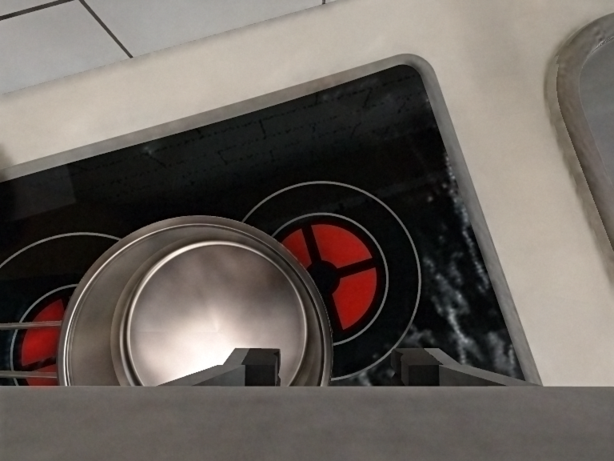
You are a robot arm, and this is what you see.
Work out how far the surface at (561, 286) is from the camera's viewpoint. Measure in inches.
About 5.6 inches
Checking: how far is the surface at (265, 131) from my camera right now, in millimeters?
About 141 millimeters
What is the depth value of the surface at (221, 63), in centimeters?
About 14.7 centimeters
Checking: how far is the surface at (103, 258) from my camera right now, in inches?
About 4.2 inches
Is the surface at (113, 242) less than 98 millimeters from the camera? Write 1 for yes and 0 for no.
0
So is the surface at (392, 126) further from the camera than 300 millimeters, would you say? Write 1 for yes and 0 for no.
0
